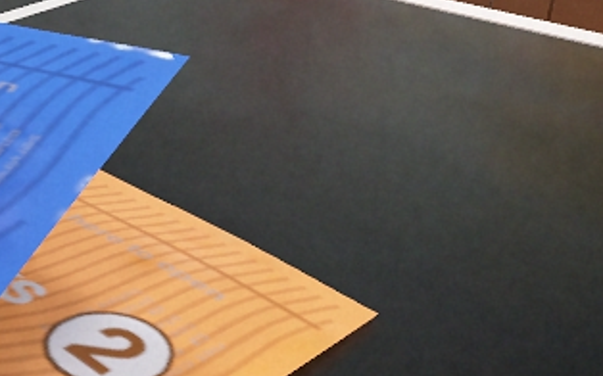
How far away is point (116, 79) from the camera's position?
187mm

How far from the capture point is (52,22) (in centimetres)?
39.4

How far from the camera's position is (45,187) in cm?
16.6

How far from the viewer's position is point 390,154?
318mm

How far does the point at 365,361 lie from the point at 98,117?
77 mm

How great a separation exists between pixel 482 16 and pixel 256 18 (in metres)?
0.11

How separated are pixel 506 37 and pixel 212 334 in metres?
0.28

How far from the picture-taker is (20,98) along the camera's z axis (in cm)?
18.2

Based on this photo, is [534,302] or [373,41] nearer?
[534,302]

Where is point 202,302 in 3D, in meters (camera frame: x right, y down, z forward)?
(-0.020, 0.023, 0.218)

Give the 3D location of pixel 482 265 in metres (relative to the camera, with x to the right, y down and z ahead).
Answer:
(0.044, 0.019, 0.261)

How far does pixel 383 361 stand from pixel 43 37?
0.305 feet

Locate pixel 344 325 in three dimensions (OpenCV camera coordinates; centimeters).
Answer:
(0.9, 2.8, 22.5)

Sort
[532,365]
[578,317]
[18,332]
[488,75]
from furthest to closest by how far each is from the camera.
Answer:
[488,75] → [578,317] → [532,365] → [18,332]

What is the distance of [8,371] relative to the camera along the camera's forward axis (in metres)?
0.18

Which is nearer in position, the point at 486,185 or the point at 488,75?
the point at 486,185

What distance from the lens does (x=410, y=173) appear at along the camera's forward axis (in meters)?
0.31

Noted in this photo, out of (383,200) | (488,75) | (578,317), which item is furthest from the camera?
(488,75)

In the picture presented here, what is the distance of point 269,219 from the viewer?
26.9cm

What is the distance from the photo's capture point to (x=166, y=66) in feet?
0.62

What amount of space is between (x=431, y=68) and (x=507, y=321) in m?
0.18

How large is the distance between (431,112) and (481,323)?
13.0 cm

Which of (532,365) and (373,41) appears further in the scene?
(373,41)
